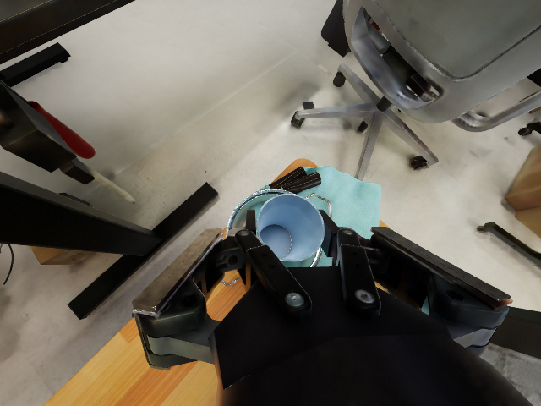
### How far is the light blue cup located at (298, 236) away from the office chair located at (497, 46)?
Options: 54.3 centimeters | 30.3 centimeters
54.3 centimeters

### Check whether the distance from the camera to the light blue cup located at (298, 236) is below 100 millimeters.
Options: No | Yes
No

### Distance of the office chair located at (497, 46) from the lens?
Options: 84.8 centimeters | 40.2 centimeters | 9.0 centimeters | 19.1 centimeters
40.2 centimeters

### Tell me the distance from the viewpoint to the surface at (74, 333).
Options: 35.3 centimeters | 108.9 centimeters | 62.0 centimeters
62.0 centimeters

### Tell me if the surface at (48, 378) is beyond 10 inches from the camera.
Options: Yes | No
Yes

